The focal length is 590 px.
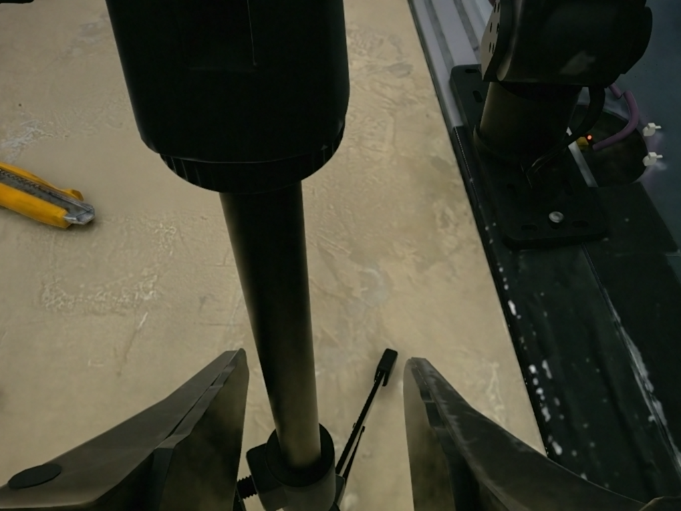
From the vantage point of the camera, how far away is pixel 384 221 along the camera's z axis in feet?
1.375

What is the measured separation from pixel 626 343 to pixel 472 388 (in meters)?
0.099

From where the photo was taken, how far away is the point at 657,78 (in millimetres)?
513

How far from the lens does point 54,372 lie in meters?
0.346

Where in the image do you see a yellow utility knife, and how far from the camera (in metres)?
(17, 181), 0.428 metres

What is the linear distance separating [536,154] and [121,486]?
1.329ft

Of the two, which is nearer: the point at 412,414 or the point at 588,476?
the point at 412,414

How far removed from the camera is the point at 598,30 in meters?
0.328

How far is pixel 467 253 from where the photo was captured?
40.2cm

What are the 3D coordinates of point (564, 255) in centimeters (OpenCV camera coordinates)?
(15.1, 0.0, 39.7)

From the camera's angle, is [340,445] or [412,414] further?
[340,445]

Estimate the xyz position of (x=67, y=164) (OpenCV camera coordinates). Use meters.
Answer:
(-0.211, -0.070, 0.455)

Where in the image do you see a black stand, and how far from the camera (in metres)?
[243, 84], 0.048 metres

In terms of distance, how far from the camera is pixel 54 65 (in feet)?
1.753

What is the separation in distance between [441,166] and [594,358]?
0.599ft

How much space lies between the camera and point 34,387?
1.117 ft

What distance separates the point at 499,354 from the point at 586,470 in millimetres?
77

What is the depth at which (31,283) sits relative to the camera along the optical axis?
1.266ft

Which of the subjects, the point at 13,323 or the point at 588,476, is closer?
the point at 588,476
